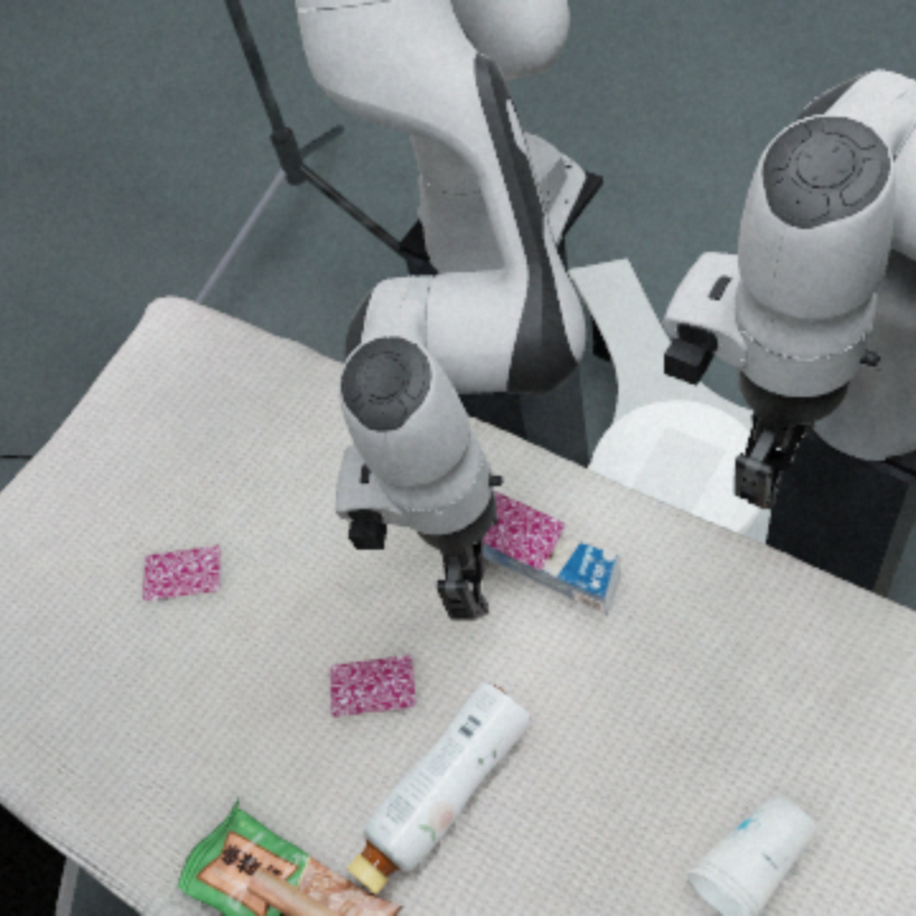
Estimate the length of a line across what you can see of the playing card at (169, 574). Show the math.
Physical span ≈ 8.8 cm
Edges: (142, 578), (220, 567)
Span in the image = sqrt((220 - 142)^2 + (578 - 567)^2) = 79 px
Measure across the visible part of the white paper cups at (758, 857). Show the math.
Physical span ≈ 11.9 cm
Edges: (711, 905), (804, 812)
Span in the image = sqrt((804 - 711)^2 + (905 - 812)^2) = 132 px
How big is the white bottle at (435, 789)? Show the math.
Physical span ≈ 19.4 cm
Edges: (374, 864), (511, 699)
Span in the image = sqrt((511 - 374)^2 + (864 - 699)^2) = 214 px
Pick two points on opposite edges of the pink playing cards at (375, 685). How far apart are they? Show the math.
Physical span ≈ 8.5 cm
Edges: (331, 691), (414, 680)
Span in the image = sqrt((414 - 331)^2 + (691 - 680)^2) = 84 px
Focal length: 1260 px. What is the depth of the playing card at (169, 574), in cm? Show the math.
Distance from the camera = focal length * physical span / span in the image = 1260 * 8.8 / 79 = 140.4 cm
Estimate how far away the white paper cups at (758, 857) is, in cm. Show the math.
Distance from the camera = focal length * physical span / span in the image = 1260 * 11.9 / 132 = 113.6 cm
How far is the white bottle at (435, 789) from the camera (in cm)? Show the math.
Distance from the camera = focal length * physical span / span in the image = 1260 * 19.4 / 214 = 114.2 cm
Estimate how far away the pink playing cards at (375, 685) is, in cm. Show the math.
Distance from the camera = focal length * physical span / span in the image = 1260 * 8.5 / 84 = 127.5 cm
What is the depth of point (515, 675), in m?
1.253
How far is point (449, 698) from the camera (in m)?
1.253
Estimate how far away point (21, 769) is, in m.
1.281
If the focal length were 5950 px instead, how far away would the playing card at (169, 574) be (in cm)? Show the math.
Distance from the camera = focal length * physical span / span in the image = 5950 * 8.8 / 79 = 662.8 cm
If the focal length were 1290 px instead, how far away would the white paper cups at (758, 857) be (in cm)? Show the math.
Distance from the camera = focal length * physical span / span in the image = 1290 * 11.9 / 132 = 116.3 cm
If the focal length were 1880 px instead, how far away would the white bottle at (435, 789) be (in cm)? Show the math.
Distance from the camera = focal length * physical span / span in the image = 1880 * 19.4 / 214 = 170.4 cm
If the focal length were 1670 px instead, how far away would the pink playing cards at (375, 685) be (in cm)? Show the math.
Distance from the camera = focal length * physical span / span in the image = 1670 * 8.5 / 84 = 169.0 cm
